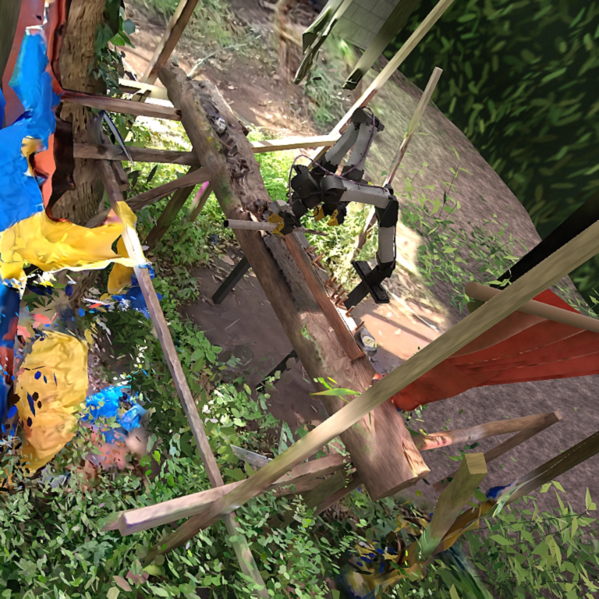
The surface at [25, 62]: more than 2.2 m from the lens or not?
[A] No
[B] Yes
A
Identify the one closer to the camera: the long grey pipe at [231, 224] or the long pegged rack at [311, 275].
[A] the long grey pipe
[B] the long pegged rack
A
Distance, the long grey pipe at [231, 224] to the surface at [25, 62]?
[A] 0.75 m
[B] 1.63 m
A
